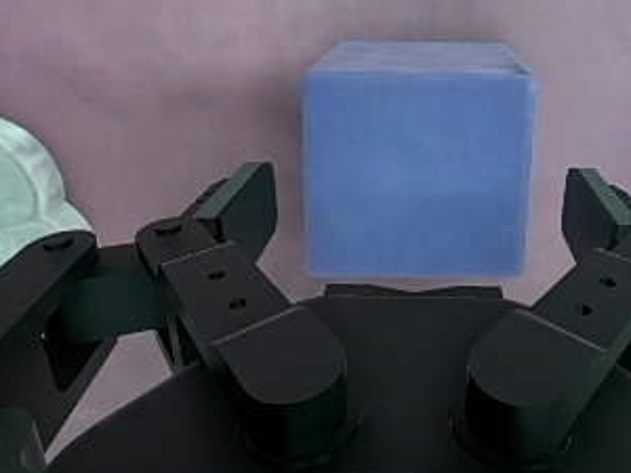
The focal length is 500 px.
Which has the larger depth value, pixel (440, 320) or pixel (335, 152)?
Pixel (335, 152).
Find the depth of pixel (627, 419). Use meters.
0.06 m.
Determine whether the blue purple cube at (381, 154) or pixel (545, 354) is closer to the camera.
Pixel (545, 354).
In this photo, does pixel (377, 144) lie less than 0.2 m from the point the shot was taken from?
Yes.
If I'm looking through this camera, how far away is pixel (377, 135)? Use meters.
0.15 m.
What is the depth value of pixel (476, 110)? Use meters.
0.14 m.
